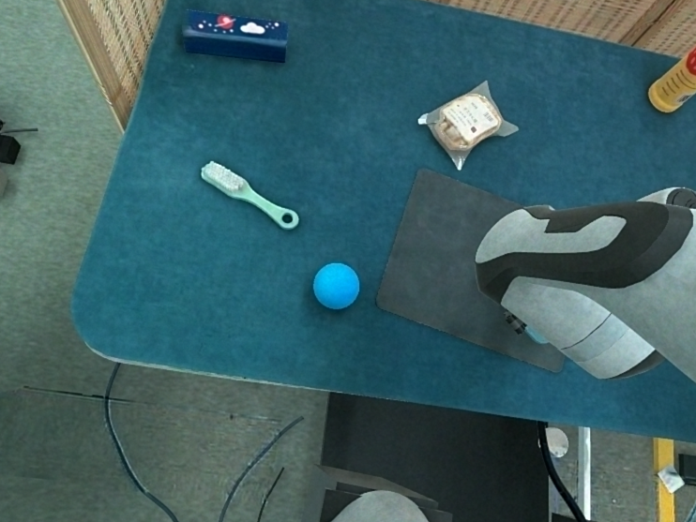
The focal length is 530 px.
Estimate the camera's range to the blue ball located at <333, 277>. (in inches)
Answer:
28.1 inches
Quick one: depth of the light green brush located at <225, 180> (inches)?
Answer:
30.5 inches
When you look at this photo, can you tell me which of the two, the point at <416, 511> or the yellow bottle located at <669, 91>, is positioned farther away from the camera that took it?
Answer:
the yellow bottle located at <669, 91>
